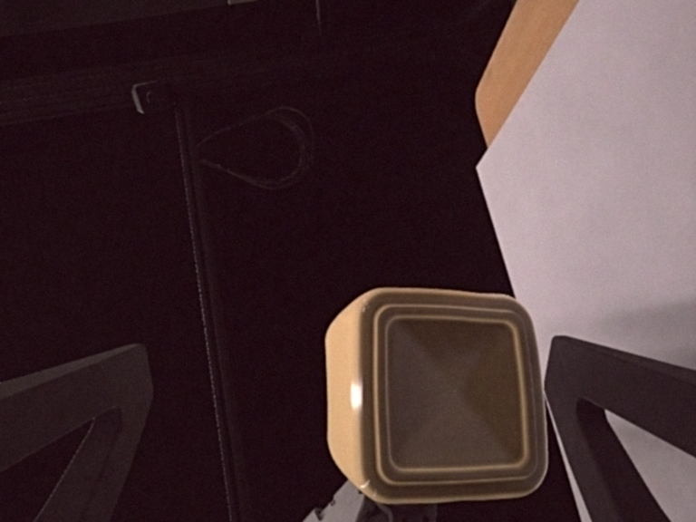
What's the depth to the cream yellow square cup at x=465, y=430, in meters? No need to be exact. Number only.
0.18
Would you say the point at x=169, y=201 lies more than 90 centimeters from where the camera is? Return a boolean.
True
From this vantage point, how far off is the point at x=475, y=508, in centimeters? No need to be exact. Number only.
128
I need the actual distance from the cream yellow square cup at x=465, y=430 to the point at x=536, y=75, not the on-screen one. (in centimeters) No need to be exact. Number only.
37
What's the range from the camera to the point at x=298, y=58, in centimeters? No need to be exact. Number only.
136
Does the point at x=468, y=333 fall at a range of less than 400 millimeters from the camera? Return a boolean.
True
